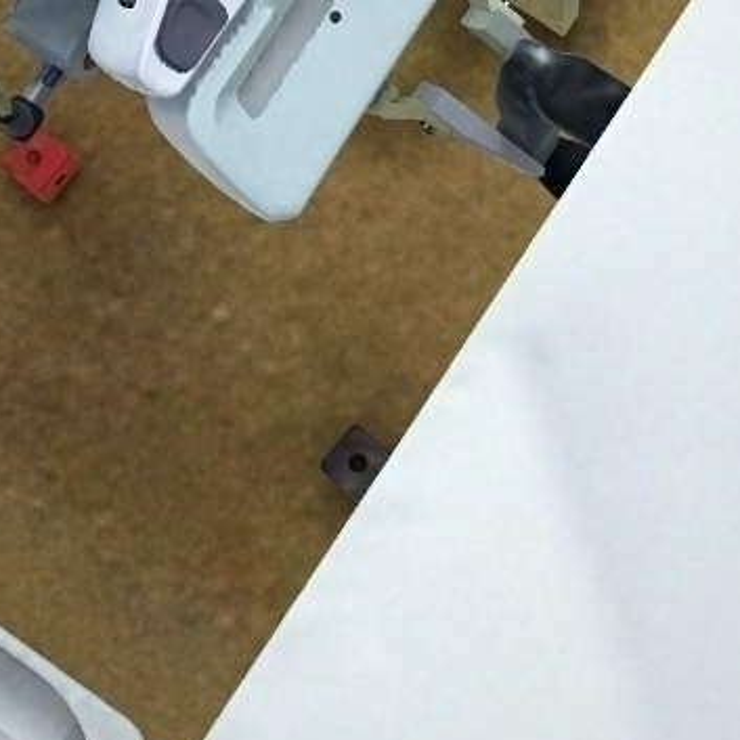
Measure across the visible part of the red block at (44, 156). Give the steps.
True span ≈ 3.5 cm
Edges: (21, 184), (58, 140)
Apparent span = √((58 - 21)² + (184 - 140)²) = 57 px
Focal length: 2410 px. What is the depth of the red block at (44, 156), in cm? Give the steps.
Depth = focal length · true span / apparent span = 2410 · 3.5 / 57 = 148.0 cm
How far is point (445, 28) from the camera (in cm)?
147.0
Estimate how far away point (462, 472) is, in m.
0.82
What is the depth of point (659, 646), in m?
0.81
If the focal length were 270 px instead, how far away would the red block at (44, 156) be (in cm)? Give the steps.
Depth = focal length · true span / apparent span = 270 · 3.5 / 57 = 16.6 cm
